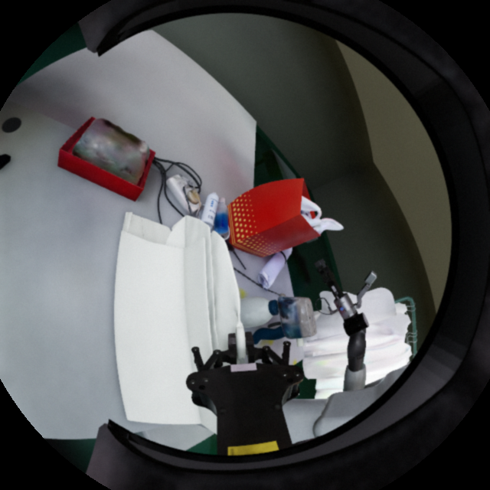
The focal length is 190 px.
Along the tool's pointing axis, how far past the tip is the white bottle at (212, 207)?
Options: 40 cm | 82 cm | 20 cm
40 cm
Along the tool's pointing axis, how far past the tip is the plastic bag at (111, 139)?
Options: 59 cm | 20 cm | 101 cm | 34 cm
20 cm
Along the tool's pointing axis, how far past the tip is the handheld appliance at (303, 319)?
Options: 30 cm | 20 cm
20 cm
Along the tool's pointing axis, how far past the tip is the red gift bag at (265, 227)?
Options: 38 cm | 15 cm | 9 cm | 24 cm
38 cm
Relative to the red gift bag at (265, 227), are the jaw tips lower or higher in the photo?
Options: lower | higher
lower
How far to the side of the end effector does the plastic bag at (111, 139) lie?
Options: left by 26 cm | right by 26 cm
left by 26 cm
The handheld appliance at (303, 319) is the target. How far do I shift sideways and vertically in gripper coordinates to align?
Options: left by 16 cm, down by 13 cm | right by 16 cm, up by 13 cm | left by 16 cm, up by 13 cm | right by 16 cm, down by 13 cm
right by 16 cm, down by 13 cm
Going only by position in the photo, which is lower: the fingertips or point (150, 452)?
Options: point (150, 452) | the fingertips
point (150, 452)
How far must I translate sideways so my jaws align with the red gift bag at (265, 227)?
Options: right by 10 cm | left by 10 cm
right by 10 cm
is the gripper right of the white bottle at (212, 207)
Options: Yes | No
Yes
